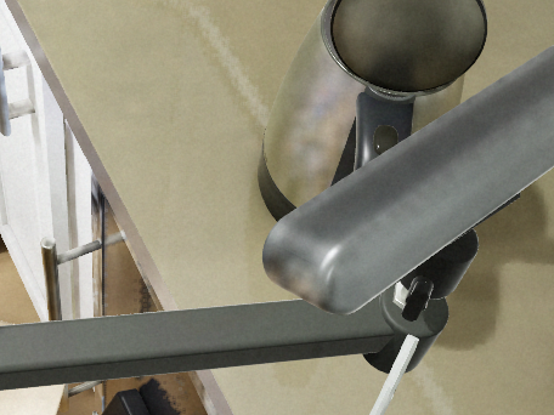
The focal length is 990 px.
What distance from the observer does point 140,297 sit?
960 mm

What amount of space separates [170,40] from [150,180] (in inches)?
5.65

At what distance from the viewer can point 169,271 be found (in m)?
0.736

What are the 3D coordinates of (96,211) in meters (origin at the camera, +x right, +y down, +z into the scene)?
(-0.181, 0.004, 0.998)

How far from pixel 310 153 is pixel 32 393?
1.177 feet

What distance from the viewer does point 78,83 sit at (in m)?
0.812

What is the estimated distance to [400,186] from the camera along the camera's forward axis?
0.347 meters

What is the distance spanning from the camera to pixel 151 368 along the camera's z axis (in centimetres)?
42.9

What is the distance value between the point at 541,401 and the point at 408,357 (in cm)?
42.5

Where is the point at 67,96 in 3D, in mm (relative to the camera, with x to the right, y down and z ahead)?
(-169, -90, 803)

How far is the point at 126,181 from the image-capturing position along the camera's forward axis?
770 millimetres

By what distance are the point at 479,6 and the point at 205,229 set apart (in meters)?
0.286

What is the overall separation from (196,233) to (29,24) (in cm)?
24.0

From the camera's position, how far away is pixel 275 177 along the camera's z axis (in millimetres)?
738

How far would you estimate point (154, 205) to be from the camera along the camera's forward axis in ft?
2.503

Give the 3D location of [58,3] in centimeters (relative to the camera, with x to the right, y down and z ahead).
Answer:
(-18.6, -17.5, 85.2)

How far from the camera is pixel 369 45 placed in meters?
0.600

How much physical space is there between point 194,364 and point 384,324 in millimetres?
86
